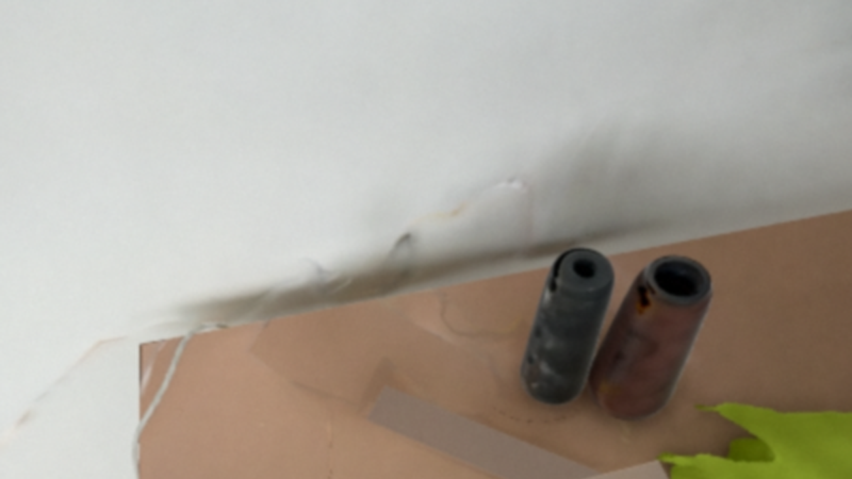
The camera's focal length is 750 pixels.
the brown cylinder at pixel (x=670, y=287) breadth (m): 0.05
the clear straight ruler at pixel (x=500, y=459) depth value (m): 0.45
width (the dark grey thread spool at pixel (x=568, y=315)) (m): 0.04
